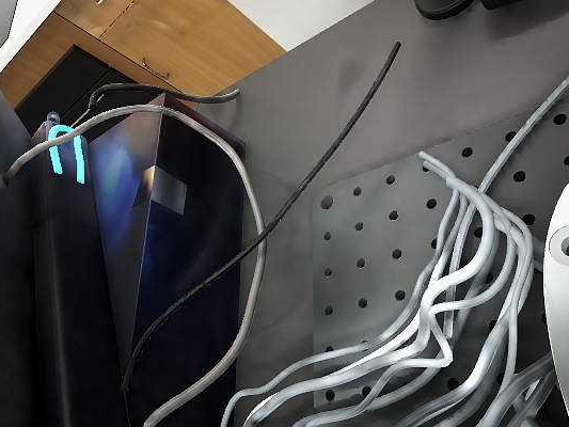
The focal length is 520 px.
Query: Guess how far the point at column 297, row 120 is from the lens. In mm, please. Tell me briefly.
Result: Close to 441 mm.
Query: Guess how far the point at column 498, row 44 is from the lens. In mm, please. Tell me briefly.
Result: Close to 336 mm.
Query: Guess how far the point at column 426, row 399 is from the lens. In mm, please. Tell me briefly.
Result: Close to 268 mm.
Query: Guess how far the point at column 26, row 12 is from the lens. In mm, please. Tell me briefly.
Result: Close to 1647 mm.
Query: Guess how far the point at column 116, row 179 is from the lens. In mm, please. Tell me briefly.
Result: Close to 415 mm.
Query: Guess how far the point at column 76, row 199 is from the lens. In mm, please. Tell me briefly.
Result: Close to 402 mm.
